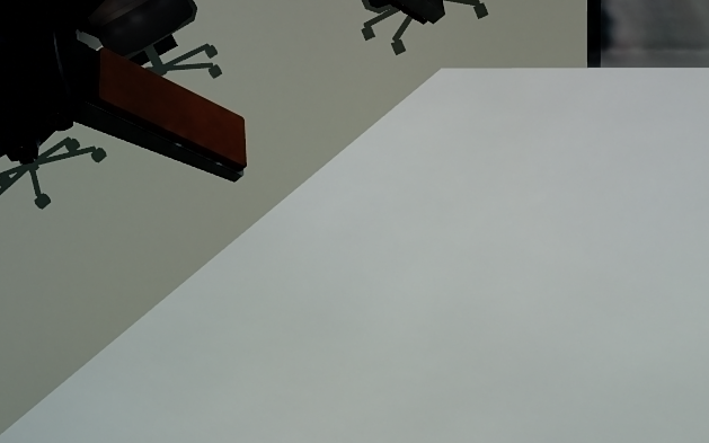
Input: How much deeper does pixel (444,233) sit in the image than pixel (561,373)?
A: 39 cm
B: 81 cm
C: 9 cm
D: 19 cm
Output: A
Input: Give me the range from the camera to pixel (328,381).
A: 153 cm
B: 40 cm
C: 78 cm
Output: A
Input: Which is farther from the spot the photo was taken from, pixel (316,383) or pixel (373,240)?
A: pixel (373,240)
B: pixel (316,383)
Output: A
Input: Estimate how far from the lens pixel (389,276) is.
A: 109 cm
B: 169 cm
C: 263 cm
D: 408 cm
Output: B
